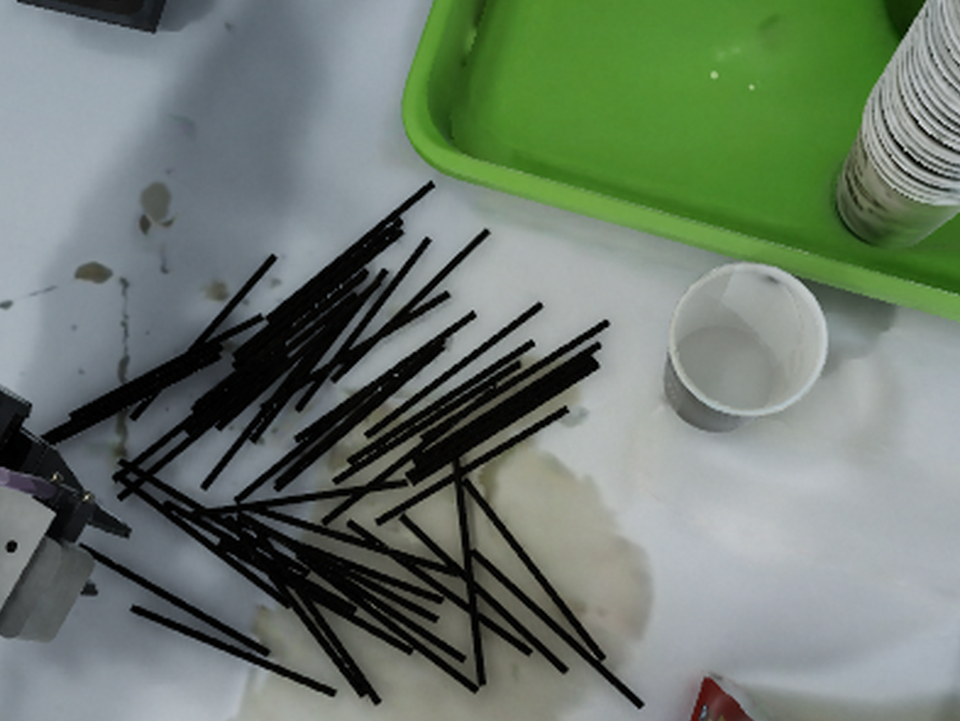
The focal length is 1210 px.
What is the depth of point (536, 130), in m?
0.65
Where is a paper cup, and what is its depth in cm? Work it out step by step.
Location: (743, 355)
Edge pixels: (664, 374), (820, 309)
Size in pixels = sqrt((820 - 664)^2 + (374 - 309)^2) = 169 px
True size ≈ 8.2 cm
Distance from the camera = focal length * true size / size in pixels = 1210 * 8.2 / 169 = 58.7 cm
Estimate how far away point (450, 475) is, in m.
0.62
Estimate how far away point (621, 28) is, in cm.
65.1
